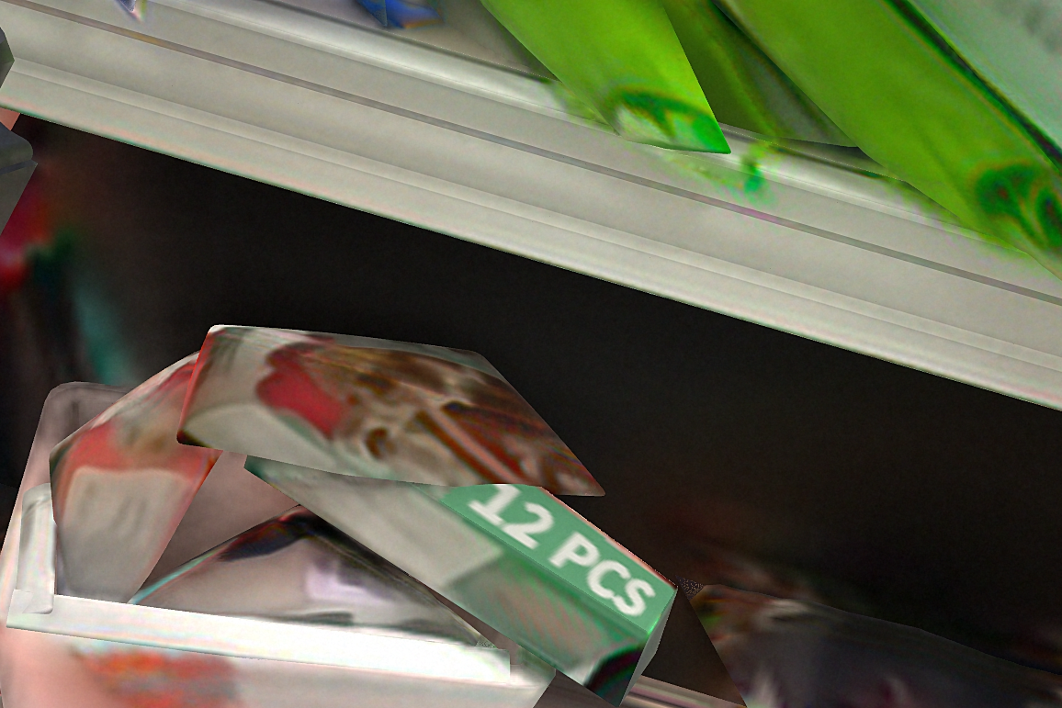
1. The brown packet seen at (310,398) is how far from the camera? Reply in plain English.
The z-distance from the camera to the brown packet seen at (310,398) is 75.5 cm.
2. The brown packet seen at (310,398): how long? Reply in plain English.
Along its longest axis, the brown packet seen at (310,398) measures 14.9 cm.
